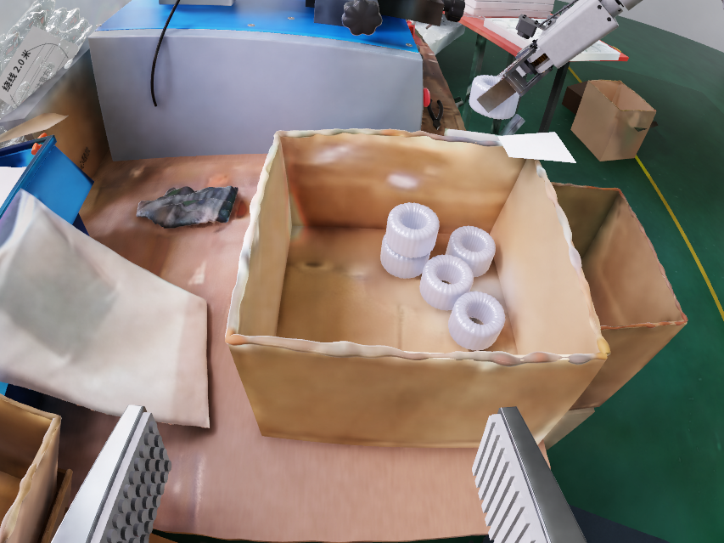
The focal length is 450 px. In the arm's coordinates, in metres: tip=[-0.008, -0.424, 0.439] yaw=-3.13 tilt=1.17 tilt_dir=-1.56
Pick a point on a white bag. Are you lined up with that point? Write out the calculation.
White bag: pixel (137, 335)
Spot straight below the gripper: (330, 537)
Gap right in the picture ≈ -0.210 m
Gap up in the picture ≈ 0.188 m
Picture right, in the arm's axes = (cos(yaw), sin(yaw)) = (cos(-3.13), sin(-3.13)) = (-1.000, -0.012)
Picture up, in the arm's axes = (-sin(yaw), cos(yaw)) = (0.012, -1.000)
Move = gap right * picture right + gap up * picture up = -0.210 * (-1.000, -0.012) + 0.188 * (0.012, -1.000) = (0.212, -0.185) m
New position = tip + move = (-0.008, -0.424) + (0.212, -0.185) = (0.204, -0.609) m
Length of the move = sqrt(0.212^2 + (-0.185)^2) = 0.281 m
Lined up (within 0.02 m)? 0.281 >= 0.02, so no
